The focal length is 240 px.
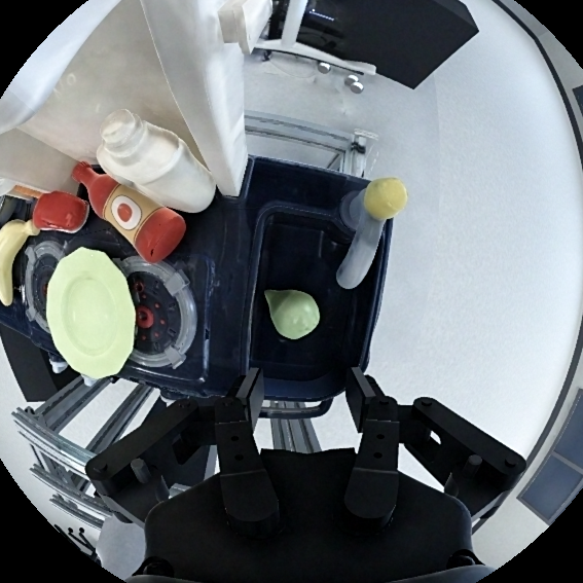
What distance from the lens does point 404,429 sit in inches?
3.28

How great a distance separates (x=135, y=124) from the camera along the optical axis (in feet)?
0.208

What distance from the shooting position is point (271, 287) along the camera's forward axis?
0.190 meters

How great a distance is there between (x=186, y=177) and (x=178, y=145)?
0.021 meters

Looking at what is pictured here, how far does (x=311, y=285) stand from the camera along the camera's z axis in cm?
19.4

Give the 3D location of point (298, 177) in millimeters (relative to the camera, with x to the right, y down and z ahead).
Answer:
(5, -81, 158)

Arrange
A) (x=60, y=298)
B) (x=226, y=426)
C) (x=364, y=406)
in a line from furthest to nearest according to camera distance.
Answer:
1. (x=60, y=298)
2. (x=364, y=406)
3. (x=226, y=426)

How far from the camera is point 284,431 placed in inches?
23.03

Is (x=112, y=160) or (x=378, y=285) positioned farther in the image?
(x=378, y=285)

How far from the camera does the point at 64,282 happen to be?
13.0 cm

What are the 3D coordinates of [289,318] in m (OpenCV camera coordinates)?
(-0.001, 0.018, 0.160)

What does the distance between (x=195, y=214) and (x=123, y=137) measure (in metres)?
0.090

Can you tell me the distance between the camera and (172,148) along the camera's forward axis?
0.080m

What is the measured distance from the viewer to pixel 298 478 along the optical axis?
55 mm

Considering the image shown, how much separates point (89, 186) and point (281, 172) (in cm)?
13.8

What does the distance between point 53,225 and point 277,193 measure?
17.0cm

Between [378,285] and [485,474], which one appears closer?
[485,474]
